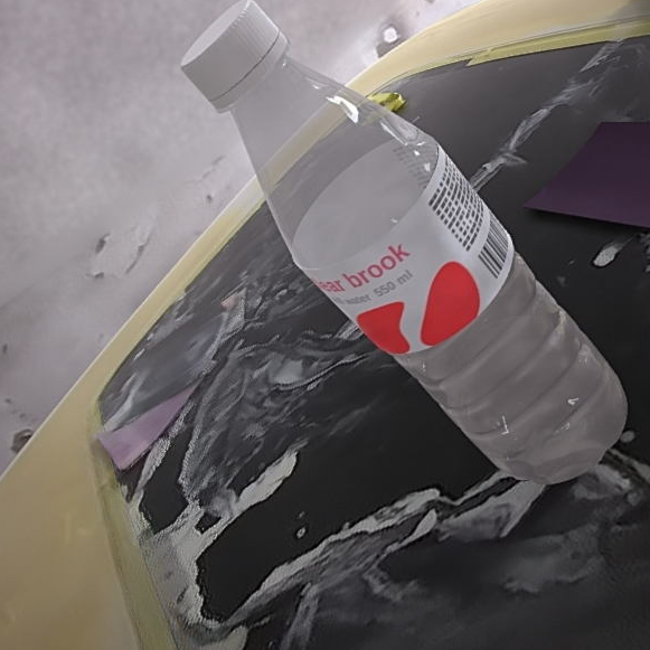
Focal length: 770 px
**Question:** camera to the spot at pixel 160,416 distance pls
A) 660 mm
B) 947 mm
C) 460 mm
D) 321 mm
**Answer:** A) 660 mm

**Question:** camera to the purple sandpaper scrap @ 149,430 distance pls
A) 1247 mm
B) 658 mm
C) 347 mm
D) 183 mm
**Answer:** B) 658 mm

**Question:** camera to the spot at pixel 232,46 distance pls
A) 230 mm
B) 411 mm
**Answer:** A) 230 mm

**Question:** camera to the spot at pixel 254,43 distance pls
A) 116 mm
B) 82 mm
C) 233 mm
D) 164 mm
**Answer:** C) 233 mm

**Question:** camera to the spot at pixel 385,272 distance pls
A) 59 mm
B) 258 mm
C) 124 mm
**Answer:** B) 258 mm

